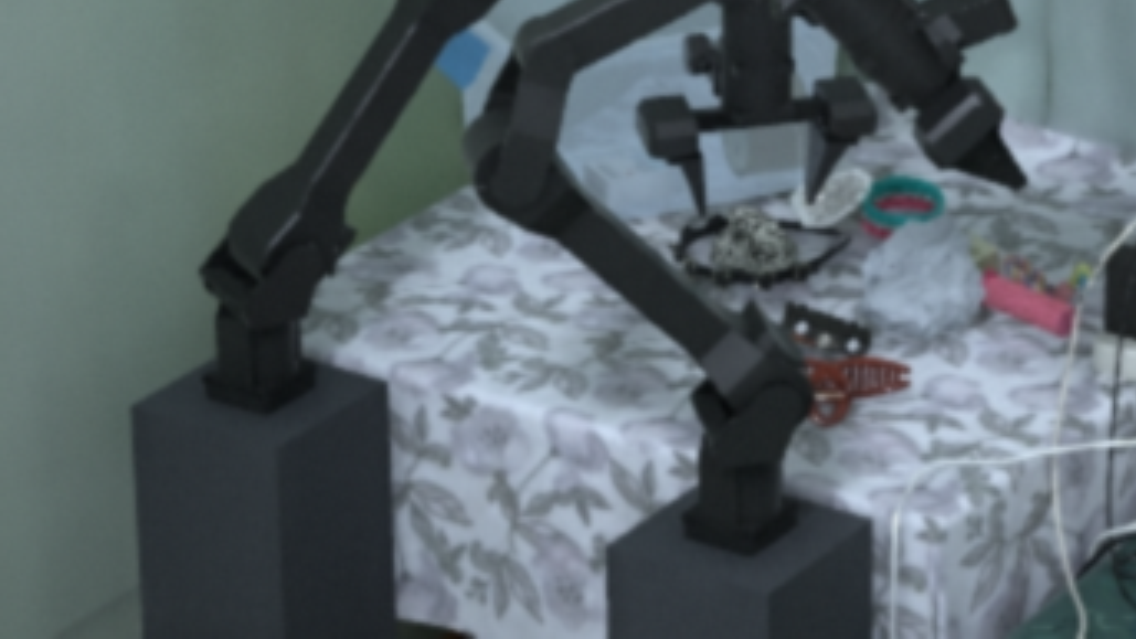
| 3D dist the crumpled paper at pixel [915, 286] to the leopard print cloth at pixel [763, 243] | 0.5 ft. |
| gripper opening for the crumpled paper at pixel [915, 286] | 0.3 ft. |
